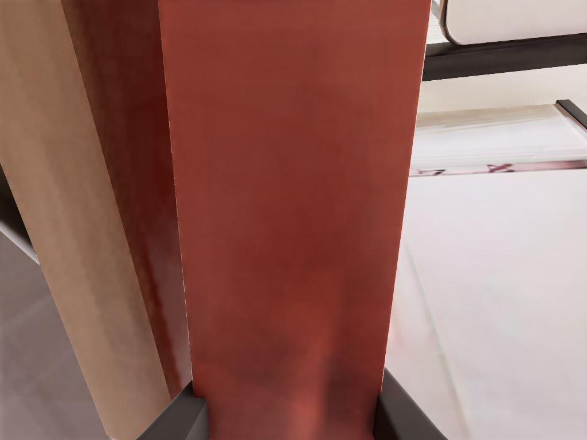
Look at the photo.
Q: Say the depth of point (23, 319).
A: 34.9 centimeters.
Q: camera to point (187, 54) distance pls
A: 6.3 centimeters.
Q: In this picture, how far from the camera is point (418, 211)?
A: 42.5 centimeters.
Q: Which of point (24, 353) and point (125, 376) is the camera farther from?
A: Point (24, 353).
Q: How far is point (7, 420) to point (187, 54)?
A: 29.9 centimeters.
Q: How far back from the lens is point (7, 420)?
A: 28.3 centimeters.
